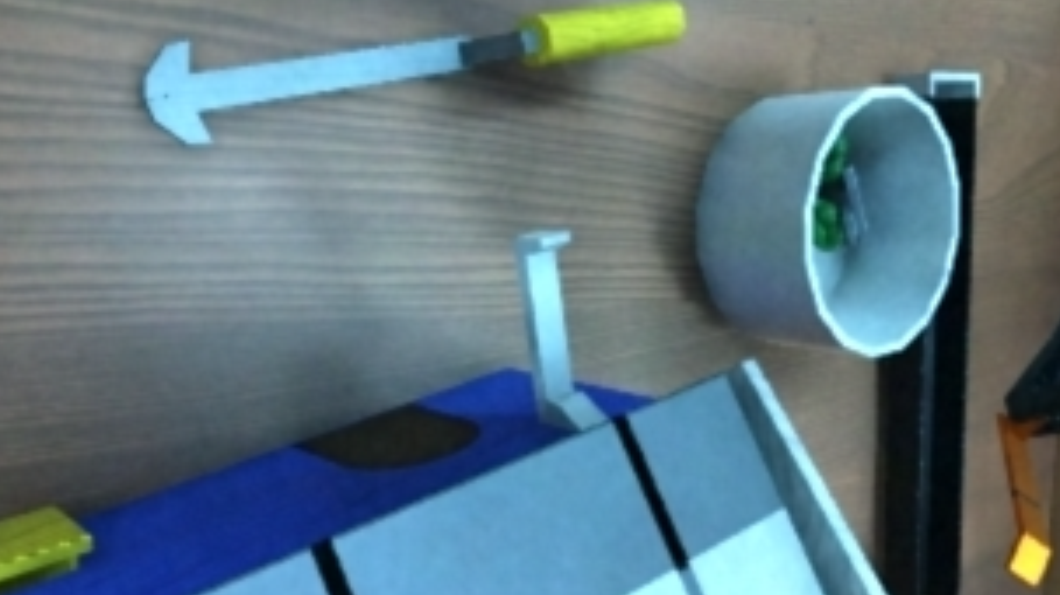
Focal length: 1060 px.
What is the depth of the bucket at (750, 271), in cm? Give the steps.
Real size ≈ 13.4 cm
Edges: (827, 91), (827, 349)
Apparent size = 349 − 91 = 258 px
Depth = focal length × real size / apparent size = 1060 × 13.4 / 258 = 55.1 cm
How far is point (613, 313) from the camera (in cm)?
54.7
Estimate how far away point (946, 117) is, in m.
0.698
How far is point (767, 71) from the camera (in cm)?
60.1
